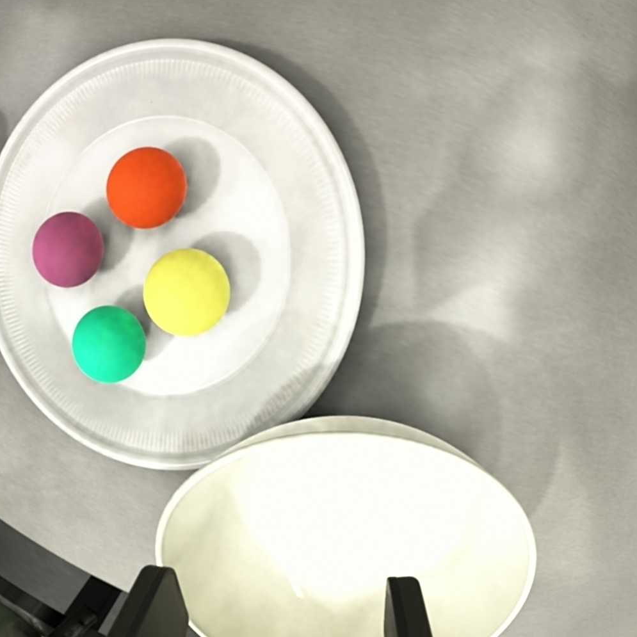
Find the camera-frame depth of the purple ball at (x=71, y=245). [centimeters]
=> ~17.3 centimeters
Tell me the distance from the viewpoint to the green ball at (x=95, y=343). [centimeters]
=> ~17.7 centimeters
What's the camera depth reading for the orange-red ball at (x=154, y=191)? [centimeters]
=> ~16.5 centimeters
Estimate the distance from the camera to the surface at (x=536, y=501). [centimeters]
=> ~22.4 centimeters
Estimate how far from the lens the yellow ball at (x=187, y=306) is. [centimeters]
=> ~17.0 centimeters
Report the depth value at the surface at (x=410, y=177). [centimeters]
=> ~19.3 centimeters
